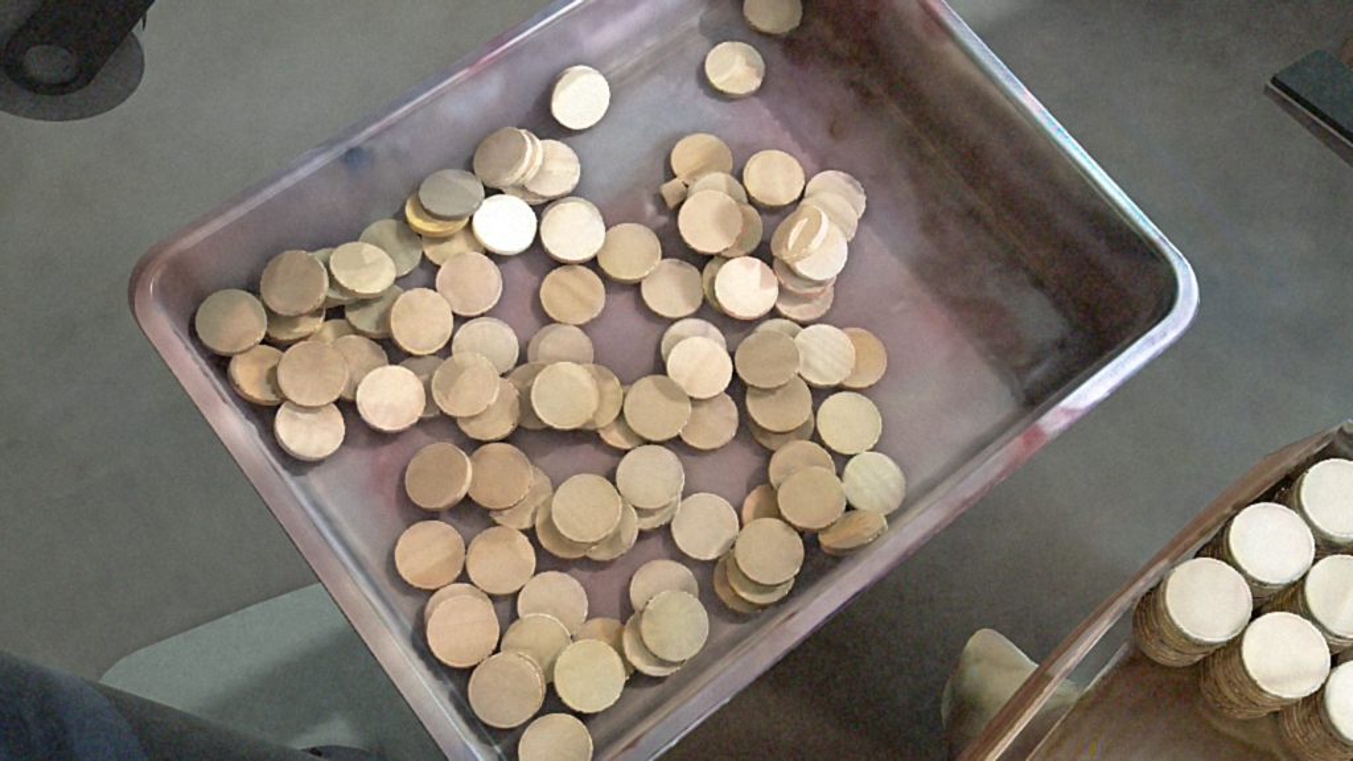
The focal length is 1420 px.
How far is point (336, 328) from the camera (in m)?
0.742
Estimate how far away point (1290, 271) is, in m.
1.355
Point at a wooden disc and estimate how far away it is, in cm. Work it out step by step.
Position in the image: (434, 467)
Opposite edges: (417, 504), (459, 449)
Apparent size = √((459 − 417)² + (504 − 449)²) = 69 px
Real size ≈ 3.5 cm
Depth = focal length × real size / apparent size = 1420 × 3.5 / 69 = 72.0 cm
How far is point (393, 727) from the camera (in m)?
1.234
